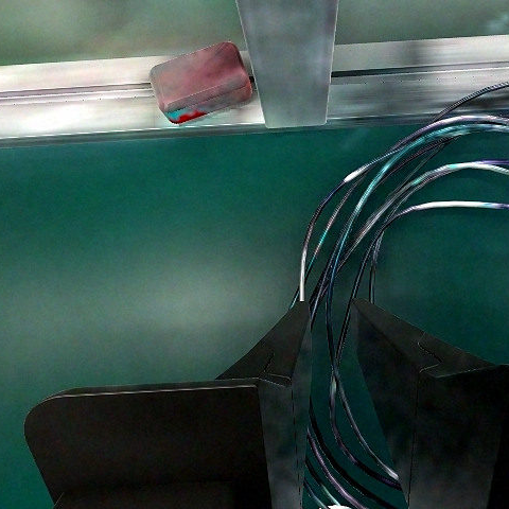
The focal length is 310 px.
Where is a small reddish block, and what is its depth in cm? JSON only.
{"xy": [225, 73], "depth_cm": 13.1}
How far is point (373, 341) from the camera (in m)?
0.08
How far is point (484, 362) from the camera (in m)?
0.06
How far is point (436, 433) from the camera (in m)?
0.05
